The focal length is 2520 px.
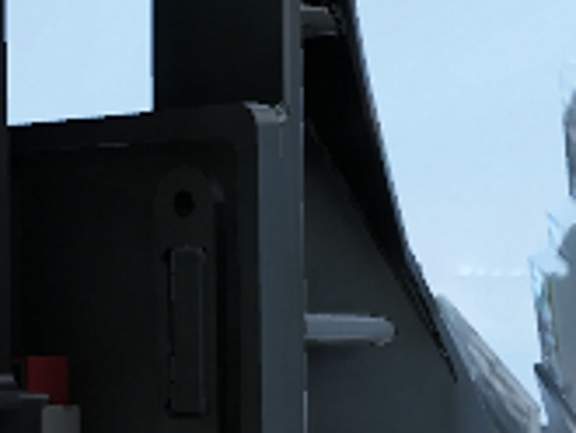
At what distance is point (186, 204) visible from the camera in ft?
0.977

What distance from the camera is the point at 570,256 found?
1.985 ft

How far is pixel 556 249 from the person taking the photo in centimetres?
61.3

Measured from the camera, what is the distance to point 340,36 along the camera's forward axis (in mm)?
316

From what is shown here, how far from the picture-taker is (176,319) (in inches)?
11.59

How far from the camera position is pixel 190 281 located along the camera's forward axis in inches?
11.55

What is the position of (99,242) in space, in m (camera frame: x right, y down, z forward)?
(-0.023, 0.003, 0.305)

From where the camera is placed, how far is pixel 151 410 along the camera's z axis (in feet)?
0.980

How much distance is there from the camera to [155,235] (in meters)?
0.297

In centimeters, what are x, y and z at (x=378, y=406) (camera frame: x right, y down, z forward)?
(1.2, 2.6, 34.1)

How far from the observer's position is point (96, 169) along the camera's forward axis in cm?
30.5
